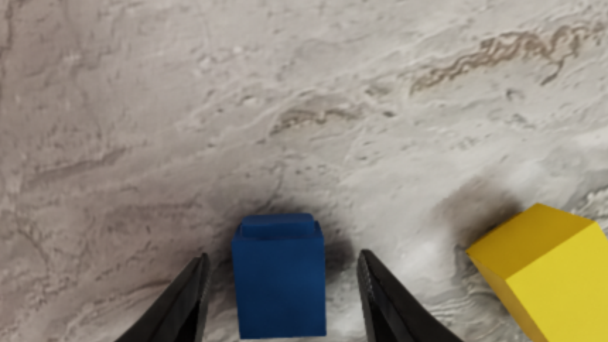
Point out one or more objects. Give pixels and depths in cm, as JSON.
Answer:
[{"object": "yellow toy brick", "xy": [530, 256], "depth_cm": 9.1}, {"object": "blue toy brick", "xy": [265, 272], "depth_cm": 9.2}]

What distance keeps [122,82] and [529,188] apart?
16.2 centimetres

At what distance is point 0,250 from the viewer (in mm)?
100

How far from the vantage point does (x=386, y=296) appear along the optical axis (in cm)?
7.6

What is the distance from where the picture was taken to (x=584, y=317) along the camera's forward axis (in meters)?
0.10

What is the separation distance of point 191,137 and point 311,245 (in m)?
0.06

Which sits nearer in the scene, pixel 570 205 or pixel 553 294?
pixel 553 294

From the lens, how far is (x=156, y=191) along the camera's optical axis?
10.0 cm

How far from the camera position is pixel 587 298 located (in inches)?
3.68

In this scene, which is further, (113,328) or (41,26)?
(113,328)

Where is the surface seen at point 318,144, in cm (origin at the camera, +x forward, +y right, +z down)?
(10.2, 0.5, -1.0)

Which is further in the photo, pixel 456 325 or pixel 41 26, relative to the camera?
pixel 456 325

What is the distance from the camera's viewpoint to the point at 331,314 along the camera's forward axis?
4.59 inches

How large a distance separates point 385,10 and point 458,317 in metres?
0.13

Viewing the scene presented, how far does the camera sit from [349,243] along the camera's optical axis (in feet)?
0.36

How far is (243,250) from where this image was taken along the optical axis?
0.294ft

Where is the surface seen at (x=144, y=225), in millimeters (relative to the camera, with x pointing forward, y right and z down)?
(103, -65, 22)

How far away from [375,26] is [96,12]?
0.10 m
